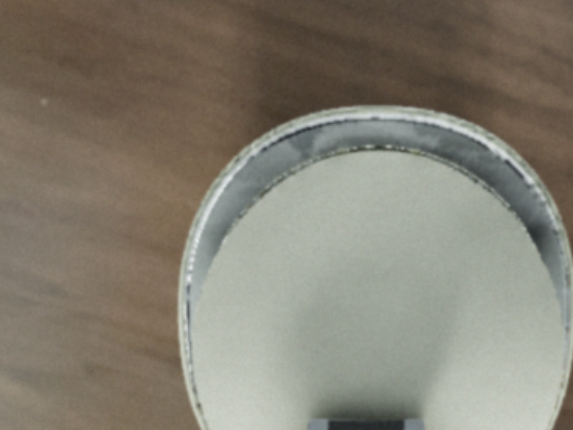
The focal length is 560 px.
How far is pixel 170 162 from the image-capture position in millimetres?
329

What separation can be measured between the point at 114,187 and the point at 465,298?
0.24 metres

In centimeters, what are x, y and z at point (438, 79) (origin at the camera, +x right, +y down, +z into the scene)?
(8.9, -7.9, 30.1)

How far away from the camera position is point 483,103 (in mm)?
298

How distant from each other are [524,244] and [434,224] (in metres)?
0.03

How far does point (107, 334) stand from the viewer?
341 millimetres

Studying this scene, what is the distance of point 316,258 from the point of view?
157mm

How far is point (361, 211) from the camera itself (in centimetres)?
15.5

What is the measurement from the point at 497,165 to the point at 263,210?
0.227ft

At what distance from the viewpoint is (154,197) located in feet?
1.09

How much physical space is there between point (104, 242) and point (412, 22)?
21.4 cm

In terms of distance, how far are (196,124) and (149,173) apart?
0.04 meters

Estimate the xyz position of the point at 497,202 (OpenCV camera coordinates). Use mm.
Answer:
(60, -4, 149)

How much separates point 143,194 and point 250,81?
0.288 feet

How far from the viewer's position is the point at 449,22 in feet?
0.98

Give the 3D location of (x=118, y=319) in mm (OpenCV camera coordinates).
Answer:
(-88, 54, 340)

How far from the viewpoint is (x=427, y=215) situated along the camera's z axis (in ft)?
0.50

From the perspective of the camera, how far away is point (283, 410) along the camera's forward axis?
15.6 cm
